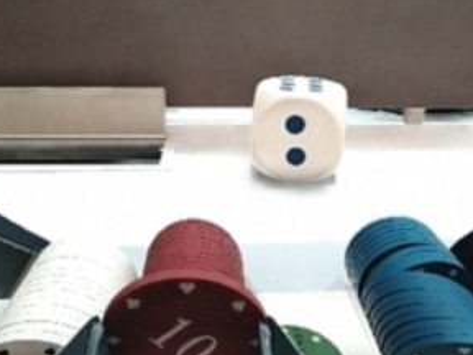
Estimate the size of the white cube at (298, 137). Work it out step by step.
Physical span ≈ 10.1 cm
Edge pixels: (298, 77), (298, 180)
Span in the image = 180 - 77 = 103 px
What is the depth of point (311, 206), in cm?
37.4
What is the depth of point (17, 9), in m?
0.50
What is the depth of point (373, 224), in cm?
17.6
